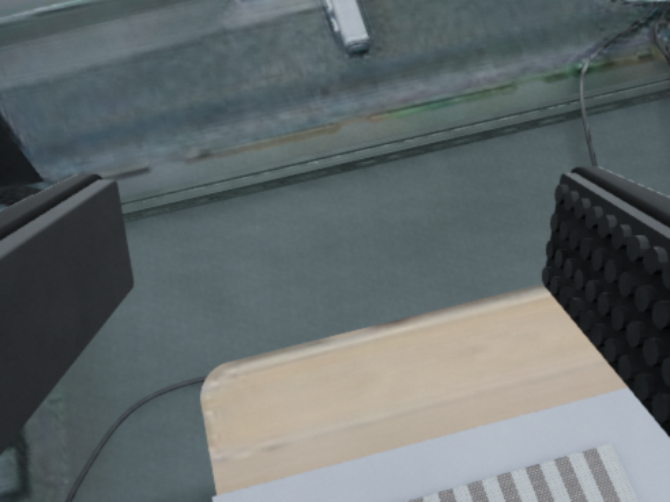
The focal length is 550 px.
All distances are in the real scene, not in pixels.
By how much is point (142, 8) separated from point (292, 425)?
4.407 ft

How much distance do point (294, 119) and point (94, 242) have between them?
1.260 m

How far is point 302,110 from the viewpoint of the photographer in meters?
1.315

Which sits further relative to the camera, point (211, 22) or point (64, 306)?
point (211, 22)

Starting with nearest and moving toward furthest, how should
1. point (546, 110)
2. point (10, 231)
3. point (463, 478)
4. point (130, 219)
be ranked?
point (10, 231) → point (463, 478) → point (130, 219) → point (546, 110)

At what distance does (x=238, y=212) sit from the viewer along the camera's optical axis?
3.917 feet

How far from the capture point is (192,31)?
55.85 inches

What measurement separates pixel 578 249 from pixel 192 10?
5.109 feet

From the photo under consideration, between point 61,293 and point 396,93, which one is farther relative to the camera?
point 396,93

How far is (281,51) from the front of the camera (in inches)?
54.87

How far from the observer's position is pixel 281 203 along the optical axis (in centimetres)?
120.6

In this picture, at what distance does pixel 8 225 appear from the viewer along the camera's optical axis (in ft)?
0.221

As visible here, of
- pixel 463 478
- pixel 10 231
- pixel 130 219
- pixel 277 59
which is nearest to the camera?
pixel 10 231

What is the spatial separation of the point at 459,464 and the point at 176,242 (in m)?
0.886

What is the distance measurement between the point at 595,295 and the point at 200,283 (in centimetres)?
109.0

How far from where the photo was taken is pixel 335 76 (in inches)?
53.54

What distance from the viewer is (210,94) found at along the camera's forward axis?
4.372 feet

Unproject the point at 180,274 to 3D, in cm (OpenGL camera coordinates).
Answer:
(-32.1, -4.8, -112.9)

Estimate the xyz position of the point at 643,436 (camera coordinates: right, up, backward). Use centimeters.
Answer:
(23.0, -13.9, -41.8)

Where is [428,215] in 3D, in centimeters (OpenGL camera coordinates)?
(19.8, 7.5, -119.8)

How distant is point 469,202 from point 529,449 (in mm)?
853

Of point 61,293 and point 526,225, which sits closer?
point 61,293

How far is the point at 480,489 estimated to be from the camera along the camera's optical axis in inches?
15.61
